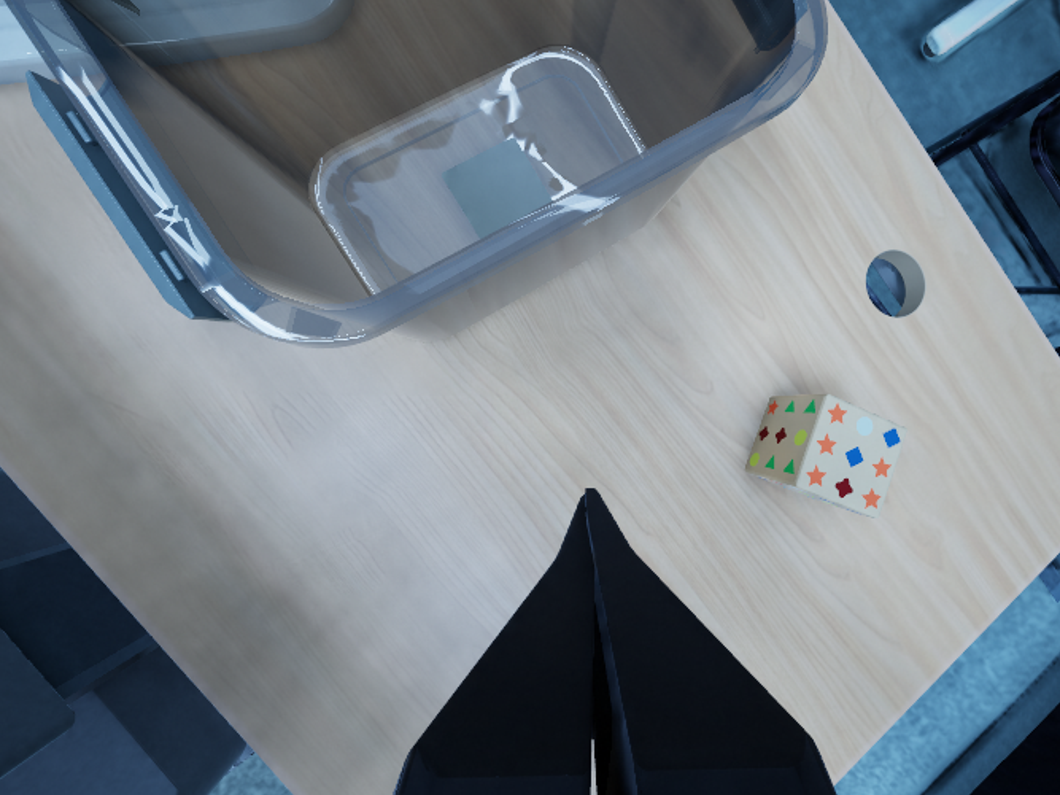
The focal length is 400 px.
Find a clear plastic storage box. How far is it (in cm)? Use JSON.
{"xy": [313, 53], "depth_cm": 19.1}
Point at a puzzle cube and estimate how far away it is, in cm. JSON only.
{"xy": [809, 461], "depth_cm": 22.6}
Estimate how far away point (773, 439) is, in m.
0.260
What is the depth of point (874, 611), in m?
0.292
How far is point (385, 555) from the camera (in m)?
0.245
